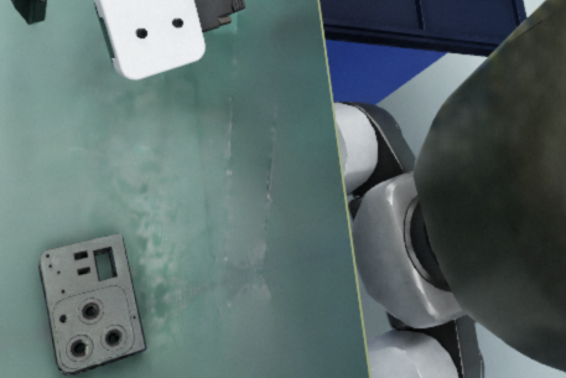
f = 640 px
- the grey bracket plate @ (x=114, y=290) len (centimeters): 7.4
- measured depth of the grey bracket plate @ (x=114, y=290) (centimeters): 40.7
